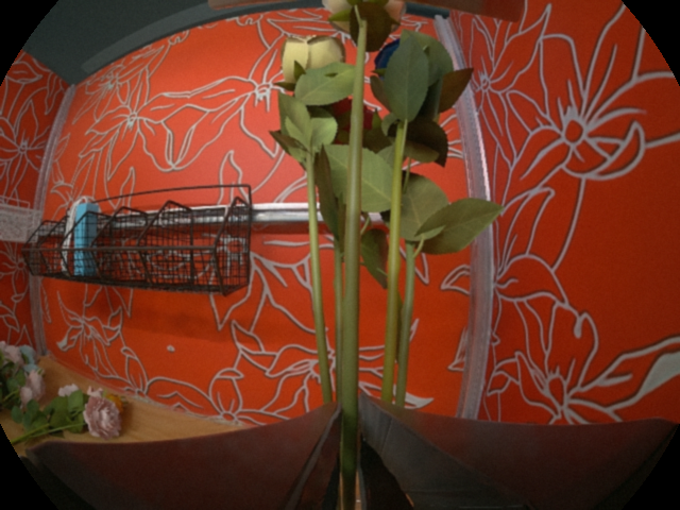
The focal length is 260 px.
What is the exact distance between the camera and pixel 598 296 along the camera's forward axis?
17.0 cm

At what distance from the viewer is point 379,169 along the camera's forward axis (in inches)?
5.03

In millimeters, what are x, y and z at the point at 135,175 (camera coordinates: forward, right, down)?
(428, -444, -172)

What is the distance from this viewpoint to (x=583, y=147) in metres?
0.176

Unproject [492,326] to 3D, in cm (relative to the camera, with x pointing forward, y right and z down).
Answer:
(38.8, 26.4, 12.4)

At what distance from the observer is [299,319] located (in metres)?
0.424

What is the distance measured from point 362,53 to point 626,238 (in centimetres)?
26.6

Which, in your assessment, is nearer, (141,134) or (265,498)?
(265,498)

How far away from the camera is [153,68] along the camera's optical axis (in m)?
0.440

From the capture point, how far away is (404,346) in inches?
3.89

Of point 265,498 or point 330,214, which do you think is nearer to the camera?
point 265,498

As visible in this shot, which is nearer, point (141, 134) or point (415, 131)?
point (415, 131)

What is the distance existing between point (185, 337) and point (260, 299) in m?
0.181

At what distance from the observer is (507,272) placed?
0.353 metres

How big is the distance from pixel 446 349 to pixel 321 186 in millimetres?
417

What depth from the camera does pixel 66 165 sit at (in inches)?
17.07

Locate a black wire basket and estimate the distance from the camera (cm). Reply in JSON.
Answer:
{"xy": [155, 286], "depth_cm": 27.6}

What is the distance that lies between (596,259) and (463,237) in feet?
0.680
